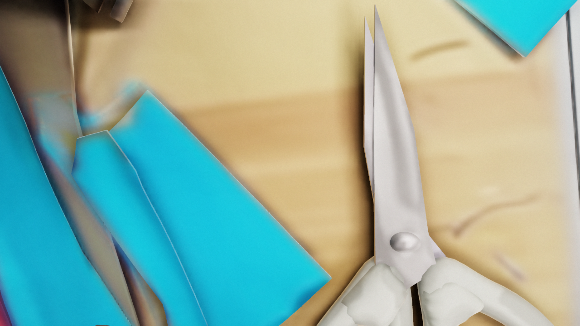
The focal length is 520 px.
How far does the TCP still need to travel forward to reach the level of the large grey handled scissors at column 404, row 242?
Still 6.2 centimetres.

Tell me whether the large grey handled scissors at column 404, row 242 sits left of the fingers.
no

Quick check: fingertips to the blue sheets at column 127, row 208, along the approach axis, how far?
Approx. 5.9 centimetres.

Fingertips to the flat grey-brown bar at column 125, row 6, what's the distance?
I'd put it at 11.6 centimetres.

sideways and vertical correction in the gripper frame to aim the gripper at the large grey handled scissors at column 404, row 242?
Move 3.6 centimetres right and 1.4 centimetres down.

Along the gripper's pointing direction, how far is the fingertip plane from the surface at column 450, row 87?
Approximately 8.9 centimetres.

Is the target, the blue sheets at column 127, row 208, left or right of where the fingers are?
Looks like left.

